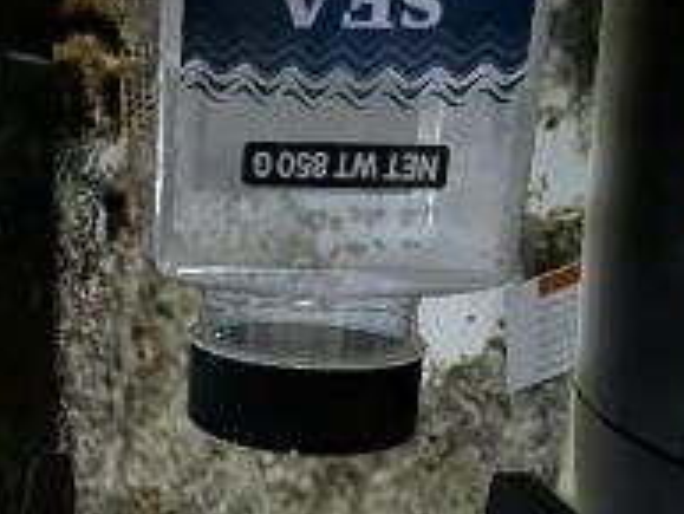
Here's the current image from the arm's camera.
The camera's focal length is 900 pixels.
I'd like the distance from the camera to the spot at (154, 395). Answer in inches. 21.4
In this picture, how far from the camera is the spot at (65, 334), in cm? 55.8
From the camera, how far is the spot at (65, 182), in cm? 54.8
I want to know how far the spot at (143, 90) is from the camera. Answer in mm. 527
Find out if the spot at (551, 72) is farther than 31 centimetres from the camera Yes
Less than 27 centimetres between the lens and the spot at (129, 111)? No
